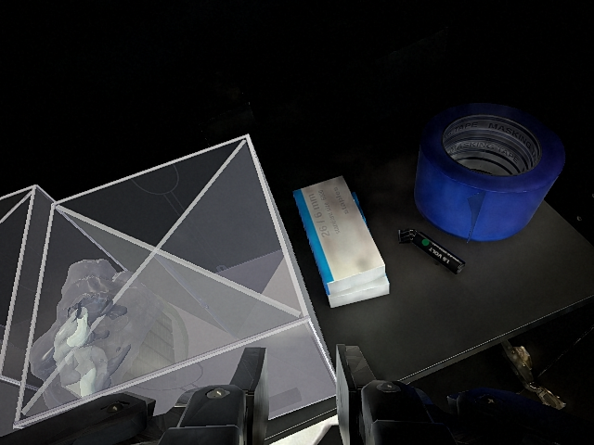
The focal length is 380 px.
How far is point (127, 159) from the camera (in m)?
0.540
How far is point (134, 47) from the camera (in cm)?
58.5
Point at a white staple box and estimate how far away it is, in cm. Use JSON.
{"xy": [336, 298], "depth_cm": 33.3}
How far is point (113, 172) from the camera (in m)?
0.529
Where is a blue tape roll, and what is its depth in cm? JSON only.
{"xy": [477, 133], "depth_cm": 37.1}
